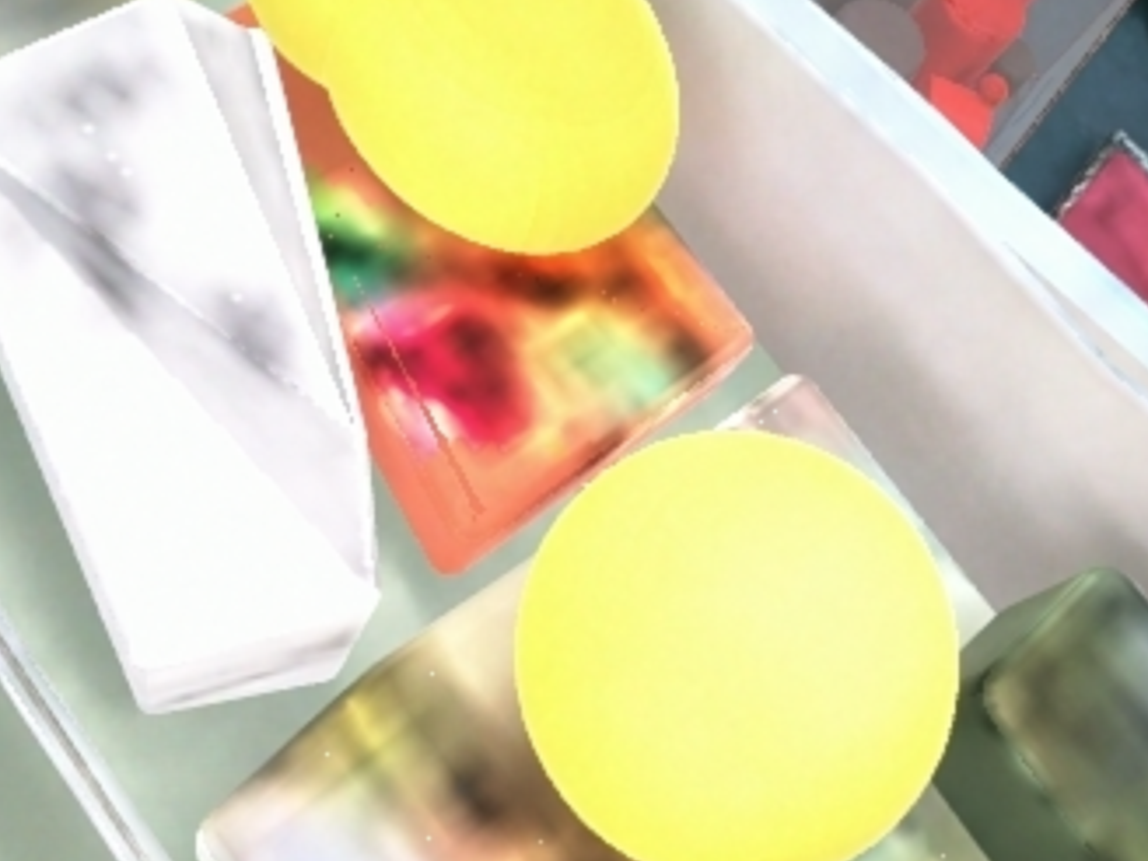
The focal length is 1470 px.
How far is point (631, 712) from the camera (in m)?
0.098
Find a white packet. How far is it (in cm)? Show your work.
Pixel: (50, 201)
Edges: (71, 28), (290, 685)
Apparent span = √((290 − 71)² + (685 − 28)²) = 693 px
Real span ≈ 5.6 cm
Depth = focal length × real span / apparent span = 1470 × 5.6 / 693 = 11.9 cm
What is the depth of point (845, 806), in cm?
9.9
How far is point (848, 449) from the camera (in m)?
0.139
